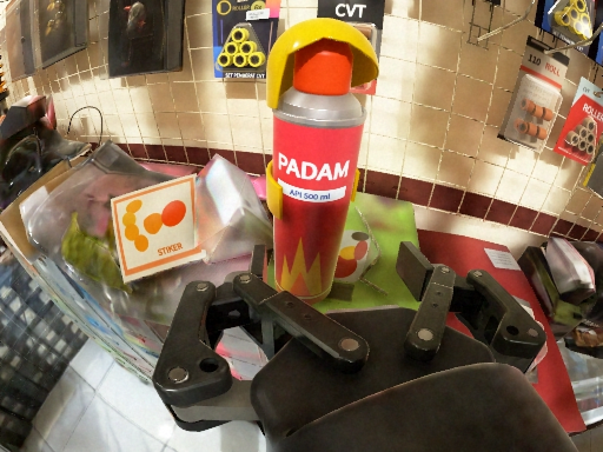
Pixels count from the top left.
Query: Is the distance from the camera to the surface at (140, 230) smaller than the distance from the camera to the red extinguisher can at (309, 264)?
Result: Nope.
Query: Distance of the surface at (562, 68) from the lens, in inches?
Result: Approximately 6.8 in.
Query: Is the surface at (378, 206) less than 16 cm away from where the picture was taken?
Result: Nope.
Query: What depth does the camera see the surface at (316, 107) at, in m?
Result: Approximately 0.128 m.
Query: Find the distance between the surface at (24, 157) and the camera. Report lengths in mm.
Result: Approximately 288 mm.
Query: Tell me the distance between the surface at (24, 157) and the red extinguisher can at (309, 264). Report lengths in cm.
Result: Approximately 52.7 cm.
